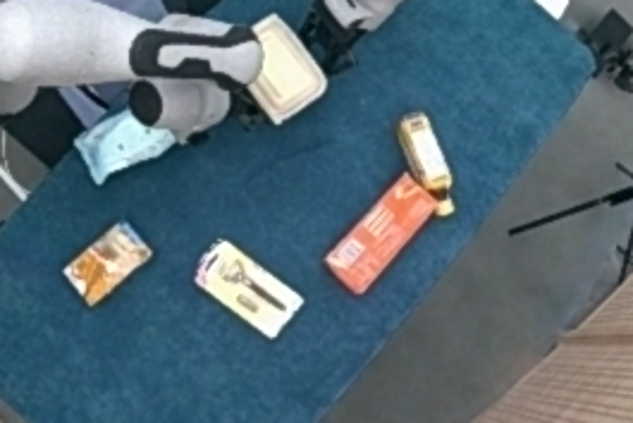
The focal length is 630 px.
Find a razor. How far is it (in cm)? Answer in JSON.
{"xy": [280, 302], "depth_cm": 115.4}
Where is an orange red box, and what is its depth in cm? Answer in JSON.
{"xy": [364, 249], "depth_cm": 114.2}
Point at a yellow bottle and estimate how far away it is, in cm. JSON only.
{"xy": [428, 170], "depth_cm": 116.5}
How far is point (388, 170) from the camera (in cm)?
122.3
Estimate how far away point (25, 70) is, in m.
0.622
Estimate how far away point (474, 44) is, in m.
1.287
